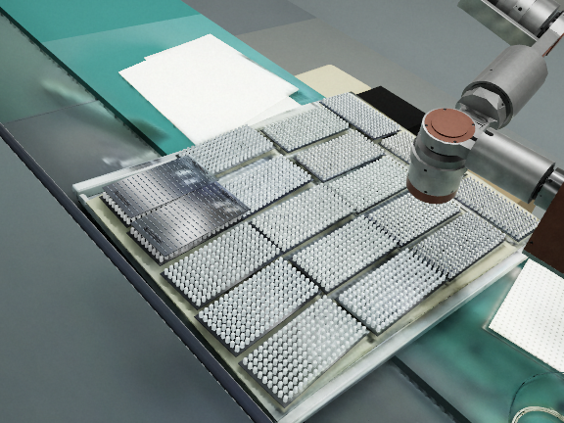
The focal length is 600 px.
What's the depth to point (55,100) in mm? Answer: Around 994 millimetres
Which is more close to camera, the white paper at (176,78) or point (522,9)? Answer: Point (522,9)
I'd like to know the distance between the white paper at (176,78) and point (218,145). Answer in mm. Answer: Around 261 millimetres
Estimate the distance that separates point (428,132) and point (546,371). Answer in mm. Answer: Around 321 millimetres
